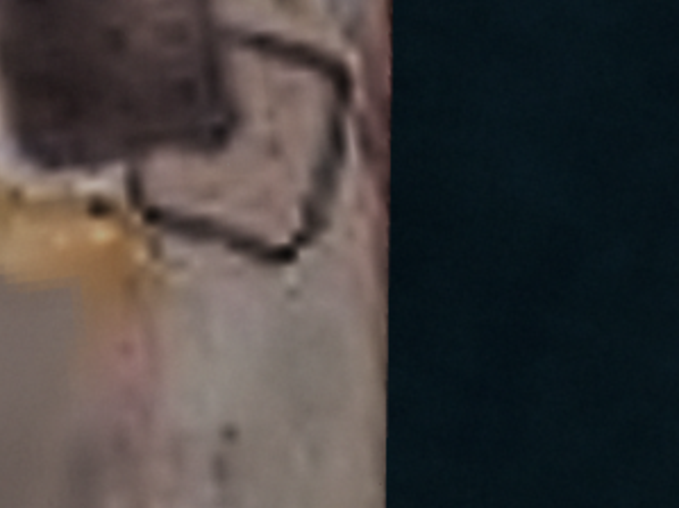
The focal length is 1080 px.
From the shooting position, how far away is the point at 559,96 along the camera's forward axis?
0.29m

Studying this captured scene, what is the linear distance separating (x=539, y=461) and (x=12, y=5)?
0.17m

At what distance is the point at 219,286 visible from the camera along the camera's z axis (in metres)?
0.14

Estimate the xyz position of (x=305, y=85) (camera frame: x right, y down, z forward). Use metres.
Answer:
(-0.005, -0.022, 0.145)

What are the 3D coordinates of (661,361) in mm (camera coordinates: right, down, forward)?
(77, 26, 272)

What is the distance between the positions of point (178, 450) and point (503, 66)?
181mm

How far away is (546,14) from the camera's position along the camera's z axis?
11.49 inches

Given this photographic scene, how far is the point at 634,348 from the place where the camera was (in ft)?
0.89

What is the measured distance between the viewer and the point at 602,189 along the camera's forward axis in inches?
11.09

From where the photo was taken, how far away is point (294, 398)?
136 millimetres

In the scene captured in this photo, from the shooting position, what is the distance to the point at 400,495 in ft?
0.83

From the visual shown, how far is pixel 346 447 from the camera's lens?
0.444 ft

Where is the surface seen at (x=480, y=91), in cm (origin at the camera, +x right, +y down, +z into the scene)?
(3.5, -4.1, 28.4)

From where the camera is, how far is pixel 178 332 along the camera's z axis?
0.444ft
